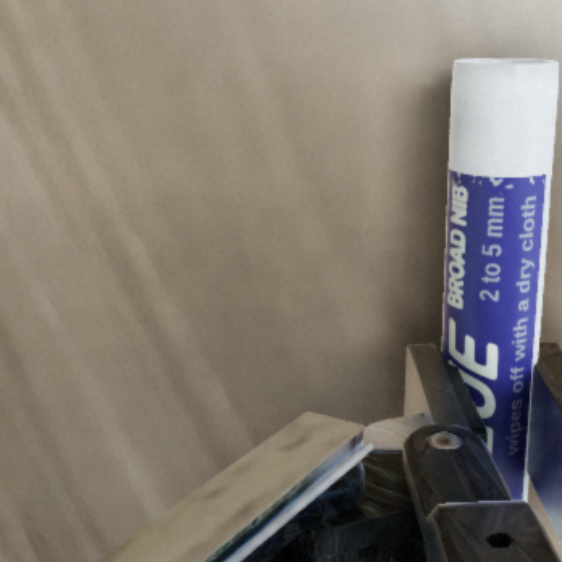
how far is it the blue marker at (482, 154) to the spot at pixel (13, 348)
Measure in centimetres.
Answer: approximately 9.8 centimetres
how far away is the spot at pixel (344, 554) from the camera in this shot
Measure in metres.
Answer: approximately 0.115 metres
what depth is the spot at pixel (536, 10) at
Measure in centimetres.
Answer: approximately 15.3 centimetres
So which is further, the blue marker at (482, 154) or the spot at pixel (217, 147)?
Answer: the spot at pixel (217, 147)
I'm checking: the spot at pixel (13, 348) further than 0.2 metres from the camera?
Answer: no
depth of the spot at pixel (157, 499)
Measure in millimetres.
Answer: approximately 183 millimetres
